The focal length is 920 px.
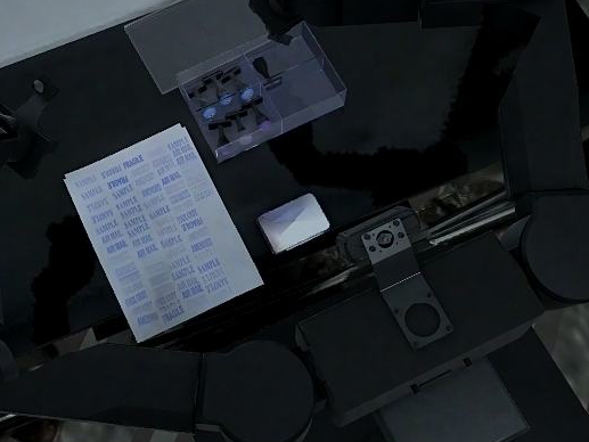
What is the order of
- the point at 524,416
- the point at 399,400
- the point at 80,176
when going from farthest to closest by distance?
the point at 524,416
the point at 80,176
the point at 399,400

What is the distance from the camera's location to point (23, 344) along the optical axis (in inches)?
54.60

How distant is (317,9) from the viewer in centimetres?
124.3

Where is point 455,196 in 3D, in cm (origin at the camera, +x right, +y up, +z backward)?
(33.7, 5.4, -199.5)

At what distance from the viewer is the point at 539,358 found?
1.636m

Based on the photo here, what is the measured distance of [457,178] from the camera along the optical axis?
1494mm

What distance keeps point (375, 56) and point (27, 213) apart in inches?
25.14

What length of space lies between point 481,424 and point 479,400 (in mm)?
28

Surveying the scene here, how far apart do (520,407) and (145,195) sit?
715mm

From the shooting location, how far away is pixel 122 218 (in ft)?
4.783

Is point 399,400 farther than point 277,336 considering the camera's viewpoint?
No

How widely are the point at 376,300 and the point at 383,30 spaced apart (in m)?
0.655

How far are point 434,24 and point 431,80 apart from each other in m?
0.302

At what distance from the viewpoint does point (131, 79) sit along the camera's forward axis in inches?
60.98

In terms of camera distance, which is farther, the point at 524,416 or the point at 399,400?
the point at 524,416

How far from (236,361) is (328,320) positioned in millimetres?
116

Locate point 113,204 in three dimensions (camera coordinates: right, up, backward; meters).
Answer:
(-0.292, 0.026, -1.466)

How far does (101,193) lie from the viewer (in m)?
1.472

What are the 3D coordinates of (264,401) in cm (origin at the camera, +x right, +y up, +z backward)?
(-3.4, -20.0, -104.8)

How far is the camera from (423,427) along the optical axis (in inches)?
45.46

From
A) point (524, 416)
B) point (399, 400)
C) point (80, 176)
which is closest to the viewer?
point (399, 400)

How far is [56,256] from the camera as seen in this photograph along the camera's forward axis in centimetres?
143.6
